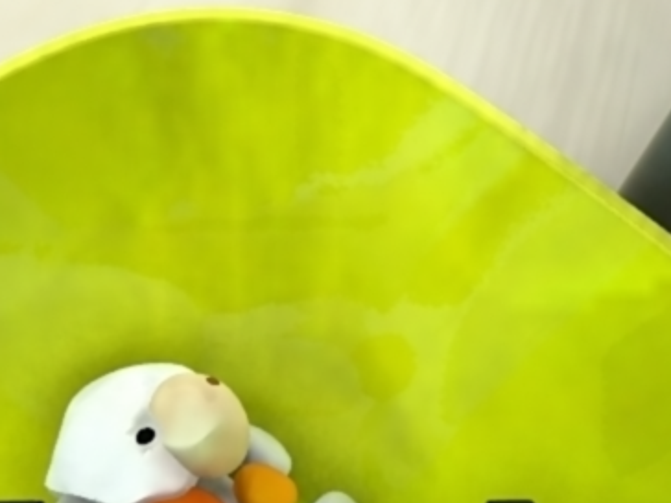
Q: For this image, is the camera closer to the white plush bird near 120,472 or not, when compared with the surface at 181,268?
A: Yep.
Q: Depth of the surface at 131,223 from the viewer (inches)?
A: 4.7 in.
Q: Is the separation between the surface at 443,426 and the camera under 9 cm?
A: Nope.
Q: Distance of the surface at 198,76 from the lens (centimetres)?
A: 10.7 cm.
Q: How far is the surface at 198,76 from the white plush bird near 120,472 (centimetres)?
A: 6.2 cm.
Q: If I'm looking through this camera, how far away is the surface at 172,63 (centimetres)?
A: 10.5 cm.
